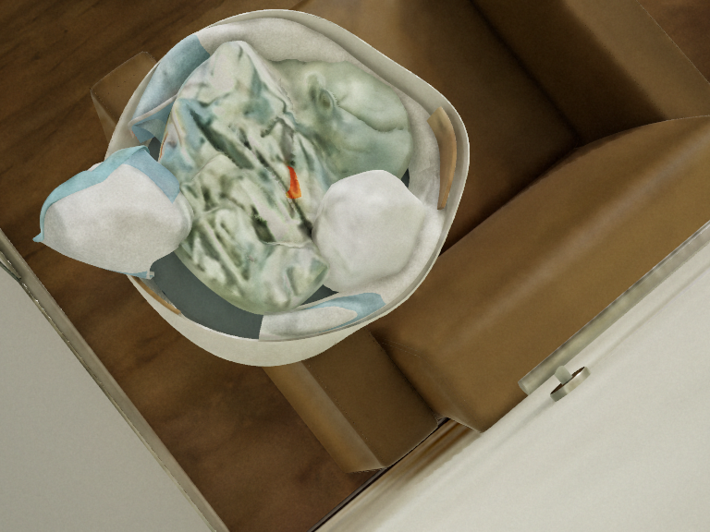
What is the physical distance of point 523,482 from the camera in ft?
2.876

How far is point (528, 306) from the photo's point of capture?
4.840 feet

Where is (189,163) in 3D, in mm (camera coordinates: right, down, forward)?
(-192, -120, 1295)

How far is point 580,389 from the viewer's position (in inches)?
44.65

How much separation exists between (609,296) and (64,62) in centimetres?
141.1

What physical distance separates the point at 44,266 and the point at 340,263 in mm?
1214

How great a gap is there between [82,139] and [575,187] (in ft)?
3.819

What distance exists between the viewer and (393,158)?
135.5 centimetres

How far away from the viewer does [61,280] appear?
90.63 inches

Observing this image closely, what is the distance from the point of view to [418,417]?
1.595 m

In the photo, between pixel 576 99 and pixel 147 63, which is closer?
pixel 147 63

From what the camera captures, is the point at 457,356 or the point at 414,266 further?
the point at 457,356

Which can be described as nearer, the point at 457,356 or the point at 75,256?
the point at 75,256

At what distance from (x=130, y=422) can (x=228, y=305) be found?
0.968 meters

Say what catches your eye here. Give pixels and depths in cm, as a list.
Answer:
- green patterned cloth [260,135]: 130.8 cm
- white laundry basket [224,344]: 129.9 cm

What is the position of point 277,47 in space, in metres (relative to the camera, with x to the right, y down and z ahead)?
(-0.094, -0.266, 1.359)

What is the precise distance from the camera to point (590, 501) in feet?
2.130

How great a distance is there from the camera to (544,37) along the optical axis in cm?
185.4
